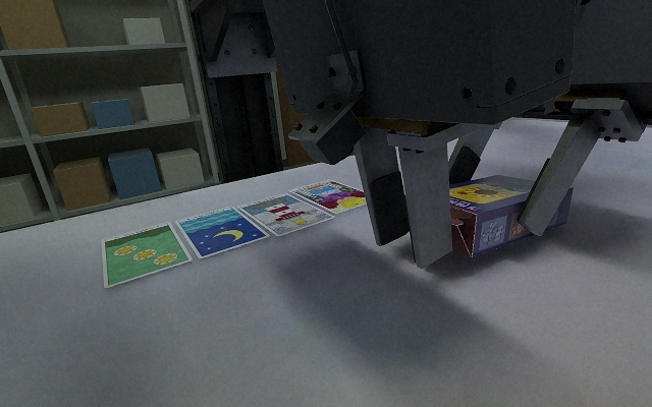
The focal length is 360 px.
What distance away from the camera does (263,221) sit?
327mm

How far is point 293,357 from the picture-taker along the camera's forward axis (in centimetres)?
16.7

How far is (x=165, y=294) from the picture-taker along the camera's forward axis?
229 mm

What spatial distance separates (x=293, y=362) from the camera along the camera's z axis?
0.164m

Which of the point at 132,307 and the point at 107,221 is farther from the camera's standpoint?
the point at 107,221

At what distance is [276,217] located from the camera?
1.095 feet

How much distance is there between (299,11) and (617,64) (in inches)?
7.13

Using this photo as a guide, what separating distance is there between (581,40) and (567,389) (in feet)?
0.675

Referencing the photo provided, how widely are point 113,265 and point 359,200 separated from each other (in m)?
0.218

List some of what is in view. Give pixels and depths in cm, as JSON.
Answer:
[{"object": "colourful tarot card", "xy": [280, 214], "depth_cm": 34.0}]

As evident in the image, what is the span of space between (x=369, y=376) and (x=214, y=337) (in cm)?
8.4

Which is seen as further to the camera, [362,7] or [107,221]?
[107,221]

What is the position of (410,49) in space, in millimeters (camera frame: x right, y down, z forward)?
(31, -57, 132)

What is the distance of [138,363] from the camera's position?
0.567 ft

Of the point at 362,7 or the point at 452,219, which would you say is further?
the point at 452,219

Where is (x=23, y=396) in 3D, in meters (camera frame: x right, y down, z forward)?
(-0.136, 0.087, 0.160)

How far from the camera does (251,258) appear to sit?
0.865 ft

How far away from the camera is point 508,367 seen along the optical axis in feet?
0.495
